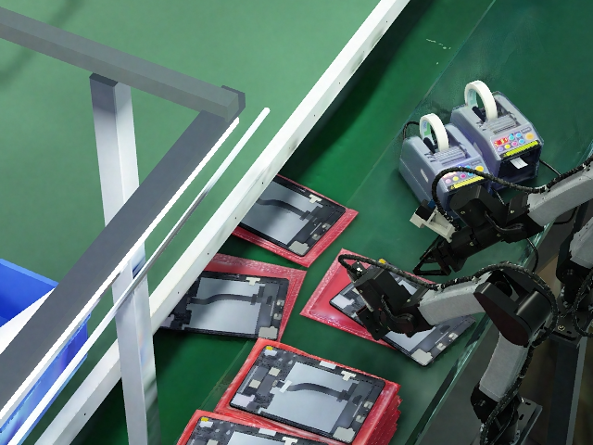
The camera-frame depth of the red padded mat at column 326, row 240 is 13.5 ft.
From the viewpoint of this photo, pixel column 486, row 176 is 12.5 ft away.
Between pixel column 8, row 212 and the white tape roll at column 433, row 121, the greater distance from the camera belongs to the white tape roll at column 433, row 121.
